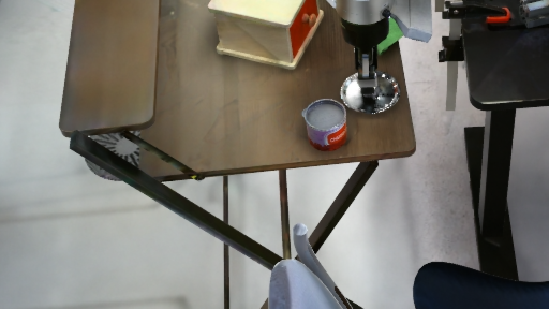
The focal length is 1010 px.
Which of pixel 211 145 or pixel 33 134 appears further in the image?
pixel 33 134

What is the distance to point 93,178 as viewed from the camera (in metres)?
2.572

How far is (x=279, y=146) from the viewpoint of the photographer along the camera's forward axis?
1.641 metres

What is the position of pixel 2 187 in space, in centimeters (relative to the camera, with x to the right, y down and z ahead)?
(-69.3, 8.3, 258.5)

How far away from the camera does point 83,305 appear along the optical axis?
2.327m

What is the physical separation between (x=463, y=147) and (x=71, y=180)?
0.991m

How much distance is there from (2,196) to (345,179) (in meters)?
0.867

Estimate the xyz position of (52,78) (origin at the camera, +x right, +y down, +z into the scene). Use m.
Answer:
(-0.620, -0.211, 2.826)

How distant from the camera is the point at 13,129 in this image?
8.906 ft

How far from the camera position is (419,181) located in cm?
245.7

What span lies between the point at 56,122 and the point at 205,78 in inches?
41.85

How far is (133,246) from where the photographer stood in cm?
242.1

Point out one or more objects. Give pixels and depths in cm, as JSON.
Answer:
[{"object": "silver pot lid", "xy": [384, 102], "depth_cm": 166.0}]

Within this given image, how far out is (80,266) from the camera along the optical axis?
2398 mm

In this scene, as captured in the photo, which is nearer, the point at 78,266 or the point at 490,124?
the point at 490,124

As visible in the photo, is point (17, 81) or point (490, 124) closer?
point (490, 124)

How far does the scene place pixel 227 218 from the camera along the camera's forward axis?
2383mm

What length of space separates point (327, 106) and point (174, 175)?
27.0 centimetres
